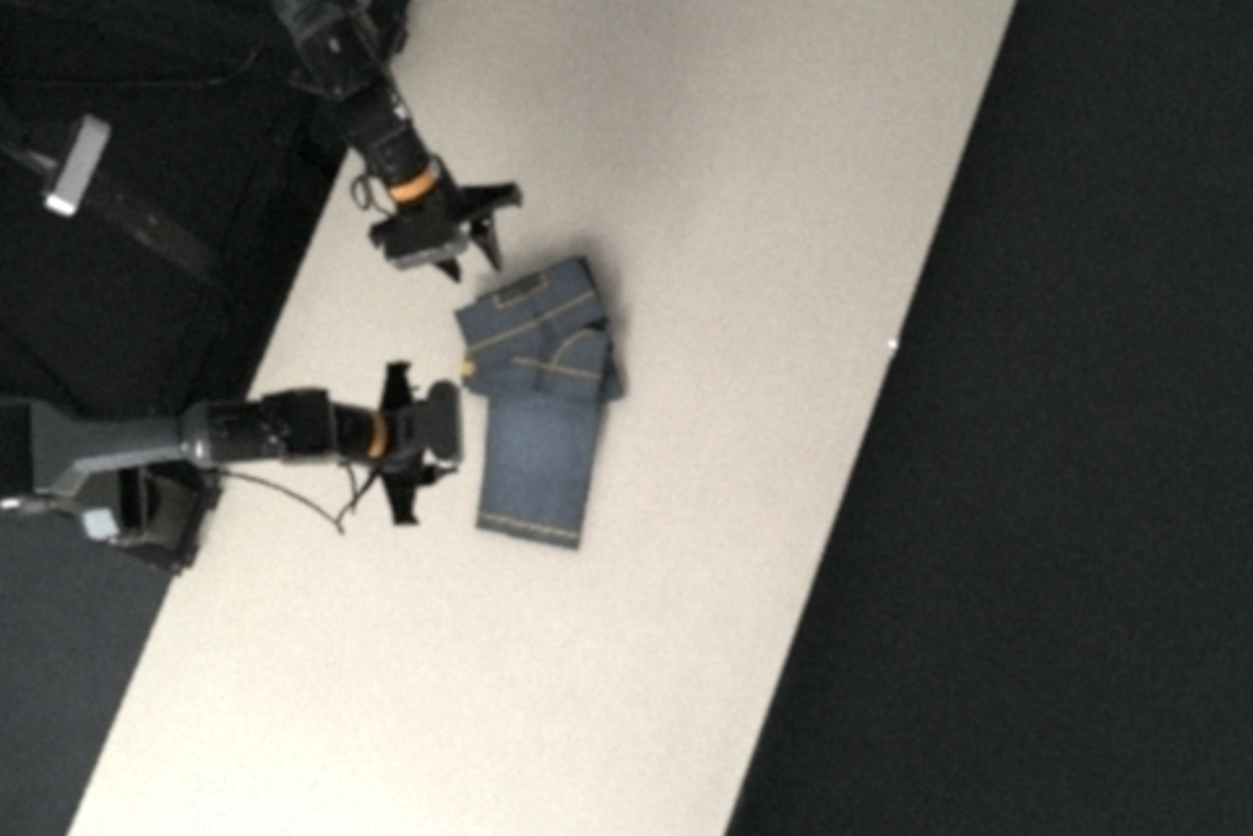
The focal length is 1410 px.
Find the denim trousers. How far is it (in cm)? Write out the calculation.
Position in the image: (530, 373)
Edges: (531, 273), (557, 546)
Apparent span = sqrt((557 - 531)^2 + (546 - 273)^2) = 274 px
True span: about 30.7 cm
Depth = focal length * true span / apparent span = 1410 * 30.7 / 274 = 158.0 cm
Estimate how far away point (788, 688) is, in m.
2.170
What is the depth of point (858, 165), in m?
1.571
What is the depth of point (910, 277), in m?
1.529
